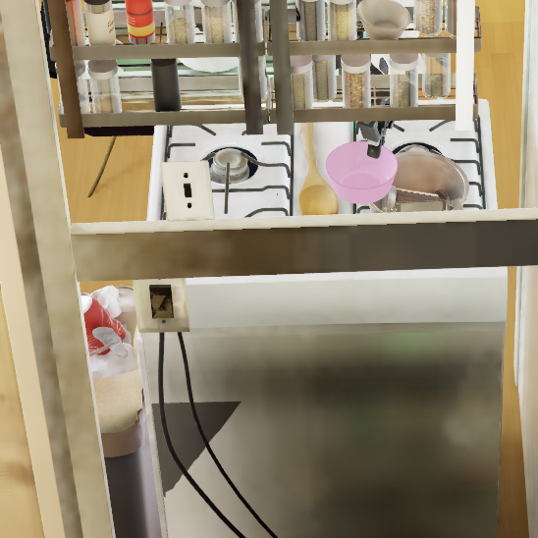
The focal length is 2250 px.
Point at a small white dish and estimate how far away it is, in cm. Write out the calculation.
Pixel: (386, 24)
Opposite edges: (359, 18), (411, 18)
Size in the image = 411 - 359 = 52 px
Real size ≈ 7.9 cm
Distance from the camera = focal length × real size / size in the image = 2250 × 7.9 / 52 = 341.8 cm
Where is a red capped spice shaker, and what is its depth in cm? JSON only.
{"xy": [136, 30], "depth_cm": 323.7}
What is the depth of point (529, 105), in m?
4.21
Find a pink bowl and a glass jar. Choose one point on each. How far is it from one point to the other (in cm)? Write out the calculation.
Pink bowl: at (353, 161), depth ≈ 375.8 cm
Glass jar: at (102, 91), depth ≈ 328.8 cm
Difference in the image plane ≈ 37.2 cm
Depth difference = 375.8 - 328.8 = 47.0 cm
Straight-line distance = √(difference in the image plane² + depth difference²) = √(37.2² + 47.0²) = 59.9 cm
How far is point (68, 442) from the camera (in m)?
3.77
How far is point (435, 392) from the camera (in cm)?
383.2
